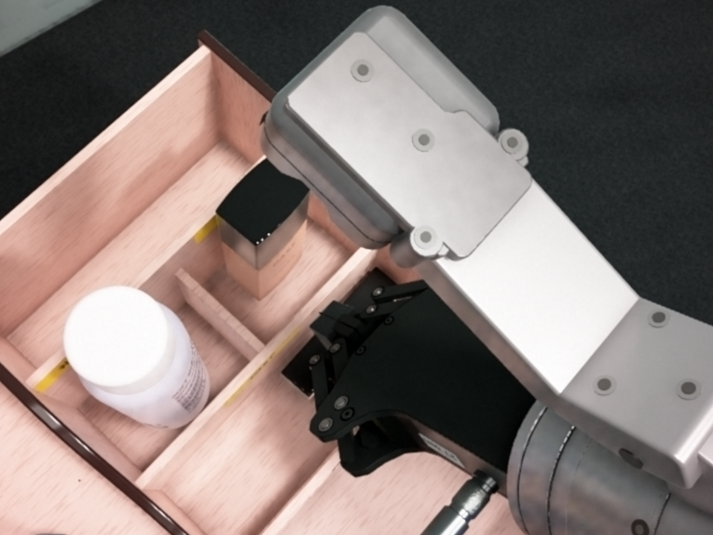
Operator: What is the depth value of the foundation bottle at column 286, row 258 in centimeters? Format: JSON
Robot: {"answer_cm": 40.1}
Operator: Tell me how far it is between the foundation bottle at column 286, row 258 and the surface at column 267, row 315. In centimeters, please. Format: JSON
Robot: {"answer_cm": 4.4}
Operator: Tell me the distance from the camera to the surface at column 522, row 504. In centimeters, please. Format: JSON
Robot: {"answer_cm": 22.3}
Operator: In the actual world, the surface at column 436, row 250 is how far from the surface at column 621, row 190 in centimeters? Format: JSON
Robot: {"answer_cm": 39.0}
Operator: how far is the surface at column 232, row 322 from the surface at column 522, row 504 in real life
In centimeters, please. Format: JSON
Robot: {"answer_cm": 18.4}
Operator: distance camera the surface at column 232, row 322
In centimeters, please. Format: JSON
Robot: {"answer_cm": 37.0}
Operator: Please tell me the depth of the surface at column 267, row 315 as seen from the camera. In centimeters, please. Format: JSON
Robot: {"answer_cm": 43.1}
